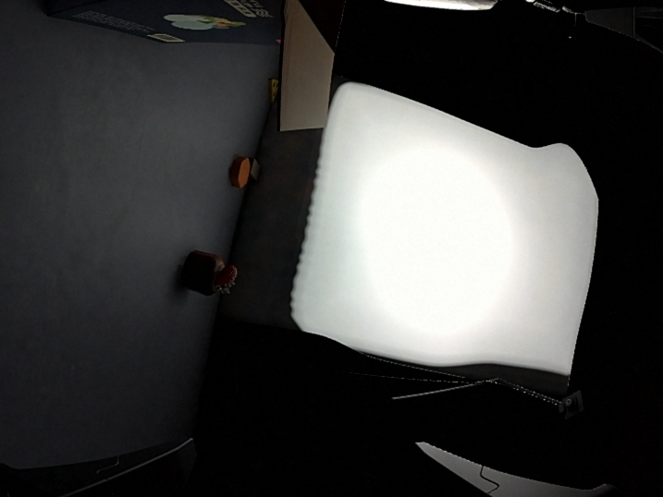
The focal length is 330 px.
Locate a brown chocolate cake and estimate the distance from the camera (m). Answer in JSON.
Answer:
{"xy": [209, 272], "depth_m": 0.404}

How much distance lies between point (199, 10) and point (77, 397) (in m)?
0.32

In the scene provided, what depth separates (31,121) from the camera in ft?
0.43

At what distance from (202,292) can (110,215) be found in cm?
19.3

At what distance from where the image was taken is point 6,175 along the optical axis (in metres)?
0.12

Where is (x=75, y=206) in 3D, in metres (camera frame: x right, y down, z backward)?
(-0.190, -0.031, -0.194)

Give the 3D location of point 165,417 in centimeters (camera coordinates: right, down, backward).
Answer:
(-24.6, 25.2, -40.7)

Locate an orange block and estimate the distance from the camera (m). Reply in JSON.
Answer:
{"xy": [243, 166], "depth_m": 0.504}

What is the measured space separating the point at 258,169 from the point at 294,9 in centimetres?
49.0

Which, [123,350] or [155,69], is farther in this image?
[123,350]

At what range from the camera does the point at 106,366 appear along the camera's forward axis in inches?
10.28

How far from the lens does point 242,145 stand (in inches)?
20.32

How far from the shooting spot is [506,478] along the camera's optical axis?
0.214 ft

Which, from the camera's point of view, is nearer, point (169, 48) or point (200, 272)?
point (169, 48)

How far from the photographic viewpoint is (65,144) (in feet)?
0.55

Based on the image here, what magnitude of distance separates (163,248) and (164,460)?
30.2cm

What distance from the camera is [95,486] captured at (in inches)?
2.06

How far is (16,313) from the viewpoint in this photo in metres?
0.15

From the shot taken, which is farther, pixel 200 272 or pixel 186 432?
pixel 186 432
